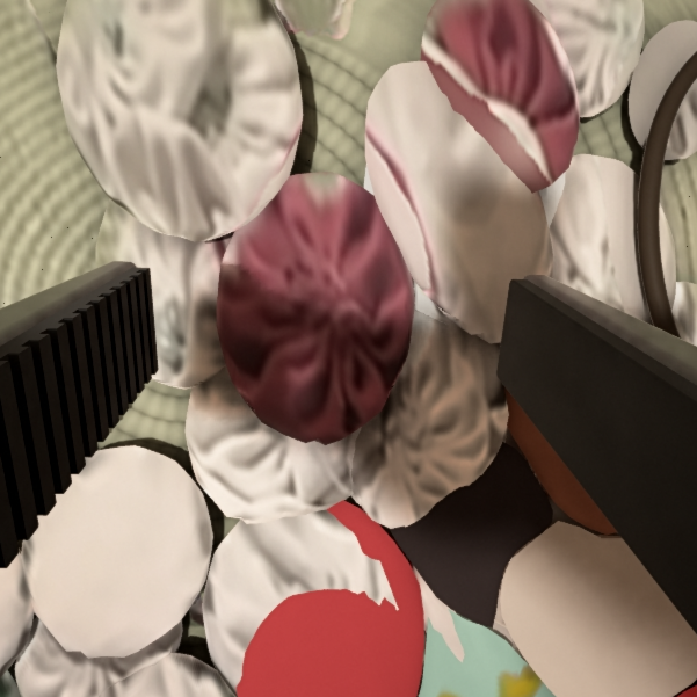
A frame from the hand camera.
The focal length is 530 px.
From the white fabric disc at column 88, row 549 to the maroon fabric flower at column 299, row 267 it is 0.096 metres.
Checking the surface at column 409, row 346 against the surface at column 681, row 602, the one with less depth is the surface at column 681, row 602.
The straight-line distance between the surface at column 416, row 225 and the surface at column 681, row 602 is 0.107 metres.
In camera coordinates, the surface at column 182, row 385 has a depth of 0.150 metres.
